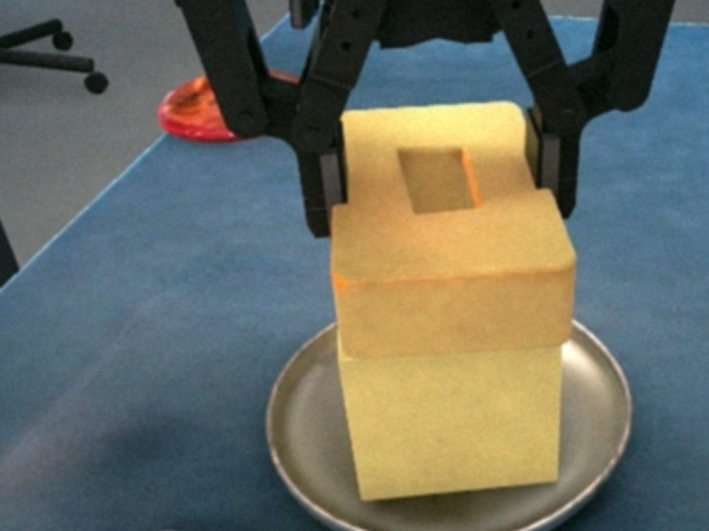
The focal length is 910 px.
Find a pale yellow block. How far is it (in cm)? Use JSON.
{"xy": [496, 270], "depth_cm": 24.5}
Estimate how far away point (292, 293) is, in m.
0.421
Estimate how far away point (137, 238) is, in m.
0.463
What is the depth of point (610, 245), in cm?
44.3
